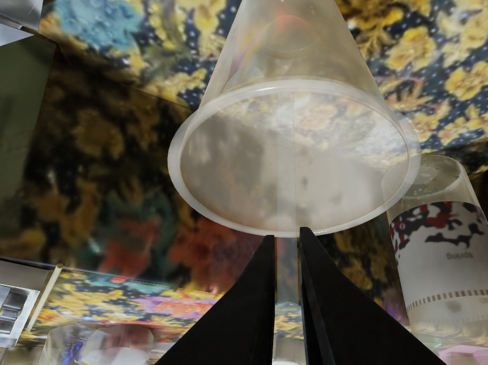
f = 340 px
the thin cream rod at 54,277 left or right of hand ... left
fingertips to the thin cream rod at 54,277 along approach axis ... 1.4 in
